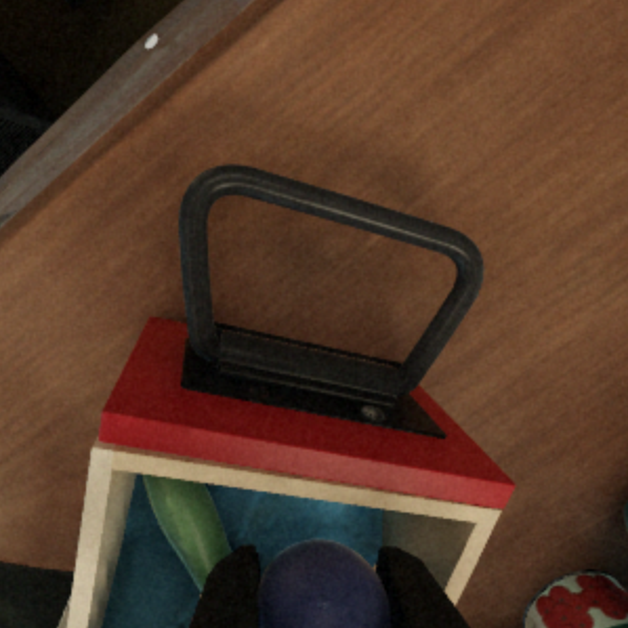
Q1. Estimate how far from the lens the drawer at (339, 440) is. Tell me briefly.
A1. I'd estimate 0.123 m.

Q2. What's the camera depth reading for the purple toy eggplant at (305, 589)? Tell me briefly.
A2. The camera is 0.102 m from the purple toy eggplant at (305, 589).

Q3. Between the purple toy eggplant at (305, 589) and the drawer at (339, 440), how far is it? Tell me briefly.
A3. Approximately 0.038 m.

Q4. Roughly how far is the spot at (150, 110) from the spot at (290, 173) in the actual scene? Tell me briefly.
A4. About 0.055 m apart.

Q5. I want the one farther from the camera, the spot at (326, 461) or the spot at (490, 22). Tell me briefly.
A5. The spot at (490, 22), by depth.

